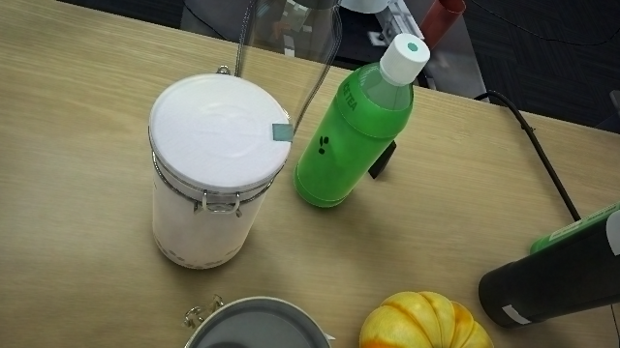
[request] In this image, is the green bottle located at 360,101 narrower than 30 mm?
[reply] no
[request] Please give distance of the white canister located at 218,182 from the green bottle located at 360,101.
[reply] 139 mm
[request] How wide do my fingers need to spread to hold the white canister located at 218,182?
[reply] 87 mm
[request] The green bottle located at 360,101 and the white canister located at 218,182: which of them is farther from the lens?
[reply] the green bottle
